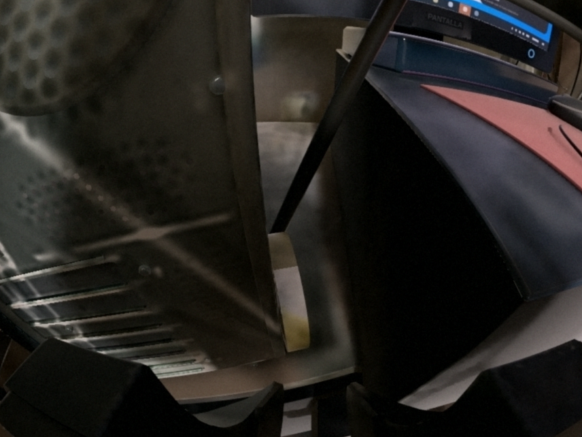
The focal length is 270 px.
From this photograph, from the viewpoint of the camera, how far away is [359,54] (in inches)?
4.88

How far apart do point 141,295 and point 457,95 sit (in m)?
0.225

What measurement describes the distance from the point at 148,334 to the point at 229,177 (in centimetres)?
11.5

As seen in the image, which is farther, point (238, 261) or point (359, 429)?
point (238, 261)

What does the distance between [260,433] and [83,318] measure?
0.112 m

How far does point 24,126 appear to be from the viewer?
0.051 m

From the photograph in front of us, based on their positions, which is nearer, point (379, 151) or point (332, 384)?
point (379, 151)

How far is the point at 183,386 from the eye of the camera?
18.1 centimetres

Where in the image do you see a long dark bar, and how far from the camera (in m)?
(364, 54), 0.122 m

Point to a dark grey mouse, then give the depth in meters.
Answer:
[574,111], 0.150 meters

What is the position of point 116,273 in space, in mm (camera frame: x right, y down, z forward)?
(-76, 23, 100)

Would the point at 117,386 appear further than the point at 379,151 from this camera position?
No

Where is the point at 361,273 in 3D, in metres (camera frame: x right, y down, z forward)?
(0.057, 0.045, 0.211)

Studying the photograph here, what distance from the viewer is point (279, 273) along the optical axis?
0.161 m

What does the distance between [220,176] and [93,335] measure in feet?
0.425

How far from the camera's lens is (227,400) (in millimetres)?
231

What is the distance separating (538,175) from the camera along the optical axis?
0.250 feet

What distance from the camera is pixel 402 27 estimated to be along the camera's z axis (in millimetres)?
270

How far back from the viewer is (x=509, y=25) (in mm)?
206
